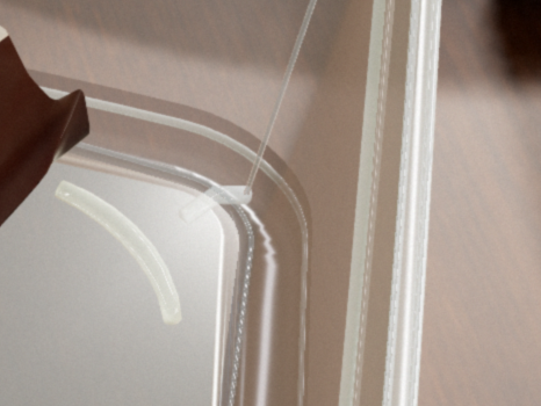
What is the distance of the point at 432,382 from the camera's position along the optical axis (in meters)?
0.515

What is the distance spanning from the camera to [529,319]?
532mm

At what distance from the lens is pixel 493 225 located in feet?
1.801

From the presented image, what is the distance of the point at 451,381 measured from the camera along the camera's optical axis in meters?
0.516

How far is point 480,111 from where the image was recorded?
0.573m

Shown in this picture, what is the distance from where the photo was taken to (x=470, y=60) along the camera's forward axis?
584 mm

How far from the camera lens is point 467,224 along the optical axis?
548 millimetres

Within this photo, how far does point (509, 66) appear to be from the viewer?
23.03 inches

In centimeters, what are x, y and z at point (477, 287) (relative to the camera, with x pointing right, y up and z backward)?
(3.8, -1.5, -53.5)

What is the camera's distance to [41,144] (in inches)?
17.16

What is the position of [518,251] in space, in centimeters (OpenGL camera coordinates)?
(4.6, -0.9, -54.5)
